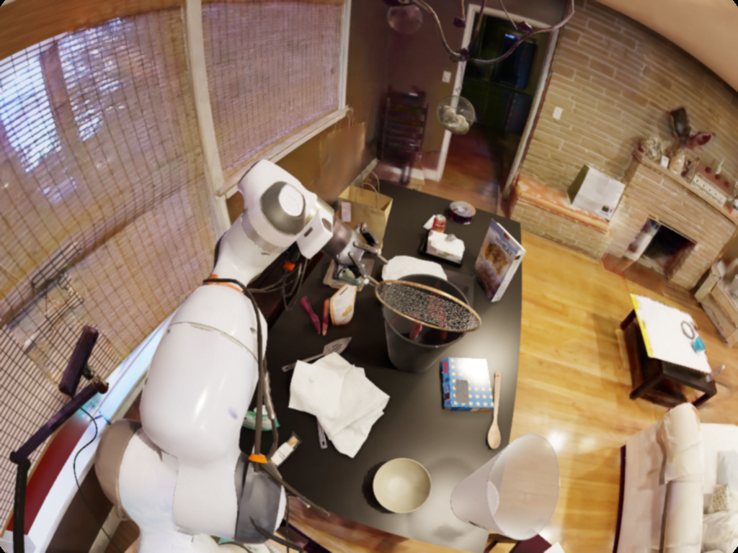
Input: In this photo, does the surface at 439,233 lie less than 150in from the point the shot was taken from? (Y/N)
Output: Y
Input: Depth to the white cloth @ 349,439, please. (in inches) Round it.
Output: 34
Input: hey which is further back, the white translucent tall bin @ 529,476 or the tall food carton @ 506,253
Output: tall food carton
Input: depth of the surface at 471,353
(in inches) Round it.
Output: 45
Input: How distant is the tall food carton @ 506,253 from the white napkin @ 315,402 in inches? Round it.
Output: 36
